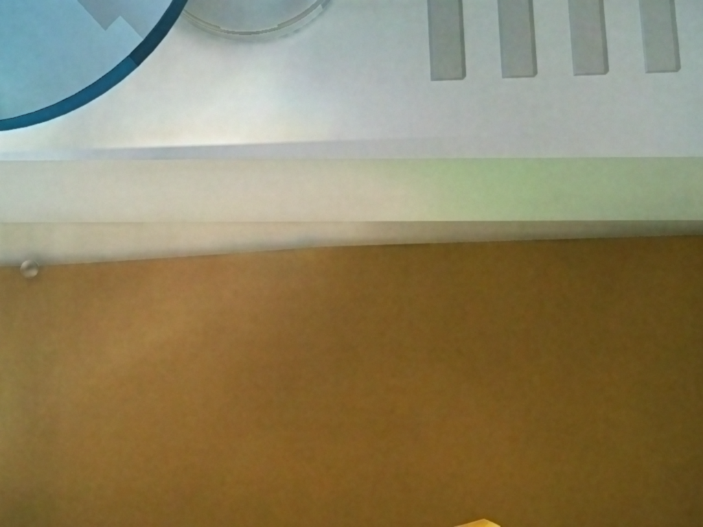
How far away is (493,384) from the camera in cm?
26.7

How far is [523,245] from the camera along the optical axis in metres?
0.274

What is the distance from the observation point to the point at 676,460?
10.31 inches

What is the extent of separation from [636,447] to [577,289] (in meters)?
0.060

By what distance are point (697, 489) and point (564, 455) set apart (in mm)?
48

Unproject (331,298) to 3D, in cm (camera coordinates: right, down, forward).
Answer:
(-0.7, 1.3, 27.3)

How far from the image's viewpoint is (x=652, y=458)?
0.860ft

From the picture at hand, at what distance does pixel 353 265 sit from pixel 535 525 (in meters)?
0.113

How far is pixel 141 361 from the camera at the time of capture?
0.890 feet

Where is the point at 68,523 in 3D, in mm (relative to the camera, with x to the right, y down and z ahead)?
(-101, 93, 264)

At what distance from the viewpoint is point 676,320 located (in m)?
0.269

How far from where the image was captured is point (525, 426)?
26.5cm

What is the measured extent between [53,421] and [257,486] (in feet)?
0.258

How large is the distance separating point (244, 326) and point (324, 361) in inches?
1.27

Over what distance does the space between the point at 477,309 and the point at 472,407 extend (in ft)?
0.117

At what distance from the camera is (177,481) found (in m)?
0.265

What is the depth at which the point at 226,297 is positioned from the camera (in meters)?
0.274

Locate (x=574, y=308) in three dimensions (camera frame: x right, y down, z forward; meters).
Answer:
(0.082, 0.016, 0.270)
